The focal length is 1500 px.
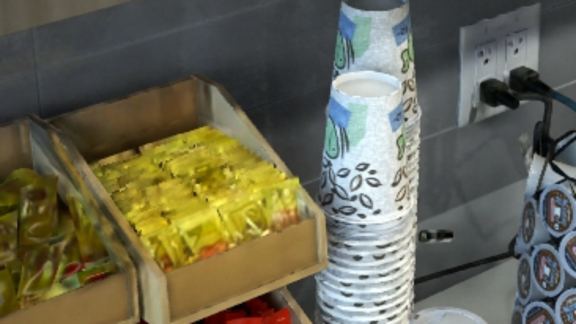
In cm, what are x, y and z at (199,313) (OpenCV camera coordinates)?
(-7.1, 12.1, 120.0)

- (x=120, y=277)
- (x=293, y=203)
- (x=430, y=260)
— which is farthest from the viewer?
(x=430, y=260)

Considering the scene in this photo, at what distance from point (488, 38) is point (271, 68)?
0.960ft

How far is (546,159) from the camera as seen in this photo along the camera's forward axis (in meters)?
1.440

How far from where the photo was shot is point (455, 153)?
1663mm

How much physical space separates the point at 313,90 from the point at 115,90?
0.770 ft

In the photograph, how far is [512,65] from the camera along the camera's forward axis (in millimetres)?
1662

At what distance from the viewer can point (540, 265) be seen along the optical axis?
1428 mm

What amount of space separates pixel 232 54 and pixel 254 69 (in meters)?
0.034

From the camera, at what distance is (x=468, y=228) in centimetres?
172.2

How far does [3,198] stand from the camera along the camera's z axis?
48.25 inches

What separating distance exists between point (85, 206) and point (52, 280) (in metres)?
0.073

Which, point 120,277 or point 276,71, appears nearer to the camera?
point 120,277

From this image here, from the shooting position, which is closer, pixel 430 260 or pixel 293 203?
pixel 293 203

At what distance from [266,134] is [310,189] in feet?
0.313

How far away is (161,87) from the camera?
52.16 inches

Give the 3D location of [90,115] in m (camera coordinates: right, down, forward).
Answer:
(-0.169, -0.040, 1.287)

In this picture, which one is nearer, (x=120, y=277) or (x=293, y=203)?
(x=120, y=277)

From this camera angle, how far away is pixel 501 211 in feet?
5.736

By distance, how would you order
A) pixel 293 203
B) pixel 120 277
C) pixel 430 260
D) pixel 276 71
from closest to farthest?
pixel 120 277 → pixel 293 203 → pixel 276 71 → pixel 430 260

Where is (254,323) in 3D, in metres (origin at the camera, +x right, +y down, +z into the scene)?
(-0.029, 0.138, 1.289)

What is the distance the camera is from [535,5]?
1.654 meters

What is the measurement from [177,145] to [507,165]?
0.544 metres
